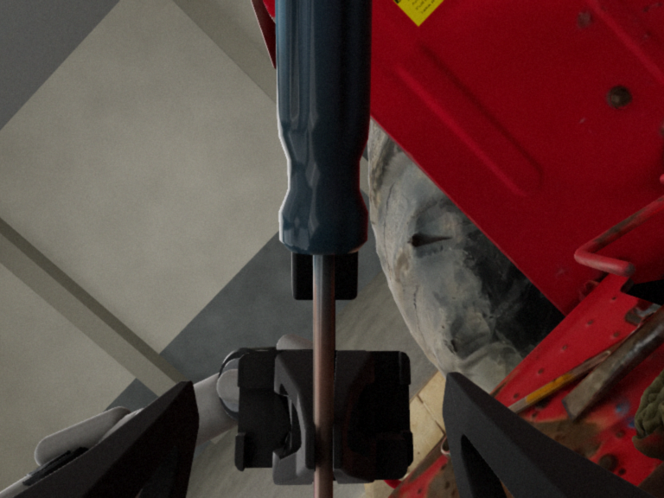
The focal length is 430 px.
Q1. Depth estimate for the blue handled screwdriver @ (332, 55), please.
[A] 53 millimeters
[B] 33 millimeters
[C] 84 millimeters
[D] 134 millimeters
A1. D

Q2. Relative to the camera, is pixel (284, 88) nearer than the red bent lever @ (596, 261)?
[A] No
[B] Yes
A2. B

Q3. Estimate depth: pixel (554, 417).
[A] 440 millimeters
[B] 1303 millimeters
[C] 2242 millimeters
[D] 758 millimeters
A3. A

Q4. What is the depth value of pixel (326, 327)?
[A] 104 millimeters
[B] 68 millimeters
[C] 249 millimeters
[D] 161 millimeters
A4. D

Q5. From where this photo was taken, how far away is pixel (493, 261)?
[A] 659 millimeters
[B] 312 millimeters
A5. A

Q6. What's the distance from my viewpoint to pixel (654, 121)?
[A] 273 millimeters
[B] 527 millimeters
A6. B

